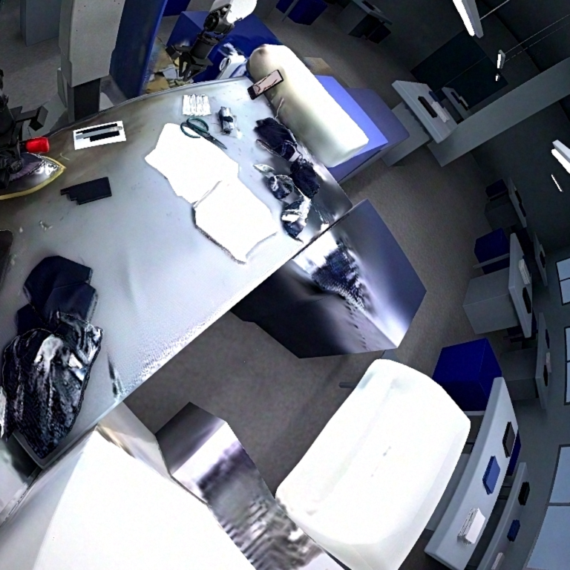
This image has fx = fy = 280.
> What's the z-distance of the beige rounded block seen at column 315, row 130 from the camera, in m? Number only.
0.962
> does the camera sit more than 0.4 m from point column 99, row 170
yes
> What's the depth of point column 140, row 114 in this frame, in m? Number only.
0.723
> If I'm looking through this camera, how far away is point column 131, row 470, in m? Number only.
0.450
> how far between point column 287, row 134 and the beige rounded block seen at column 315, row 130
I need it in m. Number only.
0.109
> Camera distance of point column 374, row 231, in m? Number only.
1.211
